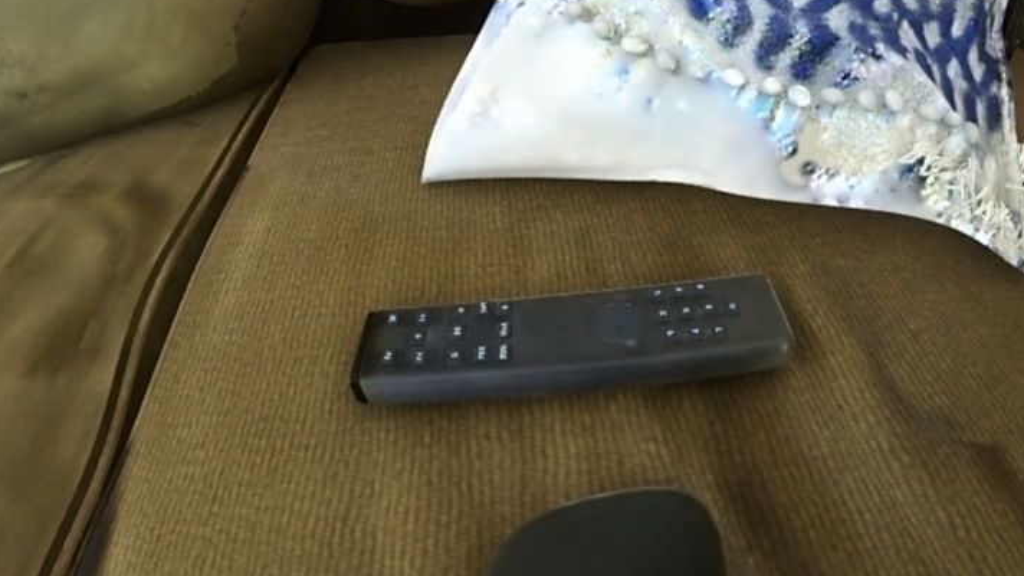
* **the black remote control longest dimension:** 17.6 cm.
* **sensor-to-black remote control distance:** 23.2 cm.
